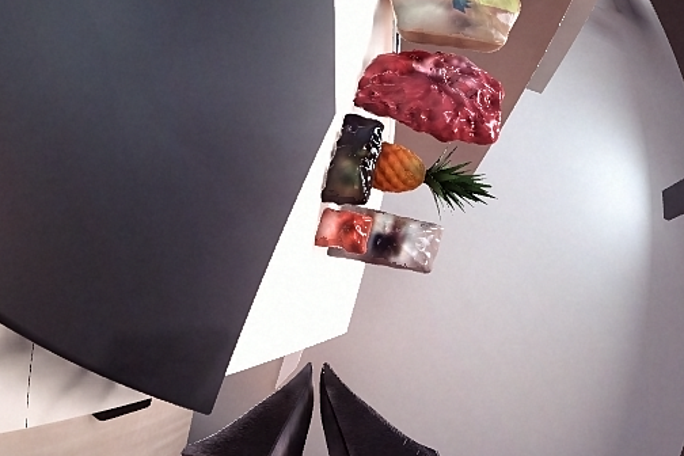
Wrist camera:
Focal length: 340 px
With the gripper opened to 30 millimetres, will the dark snack bag seen at (x=354, y=132) fit between the fingers?
Answer:
No
